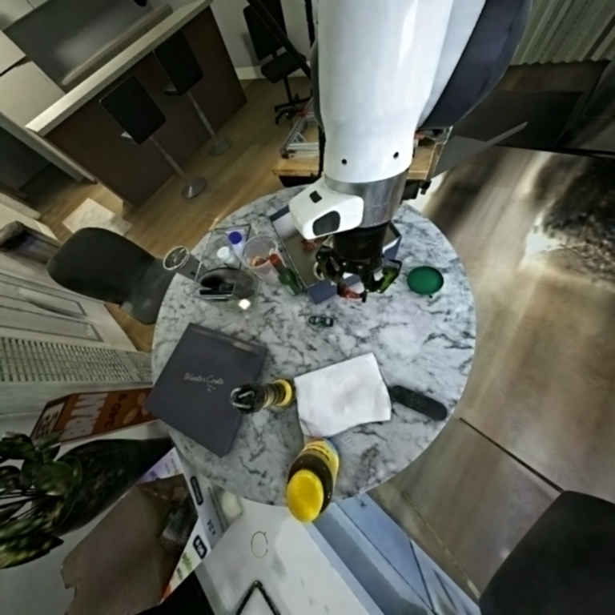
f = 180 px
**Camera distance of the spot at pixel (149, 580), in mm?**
402

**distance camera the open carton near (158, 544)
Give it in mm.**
451

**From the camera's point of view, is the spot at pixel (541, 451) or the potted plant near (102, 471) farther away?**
spot at pixel (541, 451)

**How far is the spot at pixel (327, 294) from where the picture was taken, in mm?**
527

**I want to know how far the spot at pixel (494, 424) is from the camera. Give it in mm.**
905

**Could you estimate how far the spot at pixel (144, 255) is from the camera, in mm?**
1248

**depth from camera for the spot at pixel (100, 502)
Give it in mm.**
425

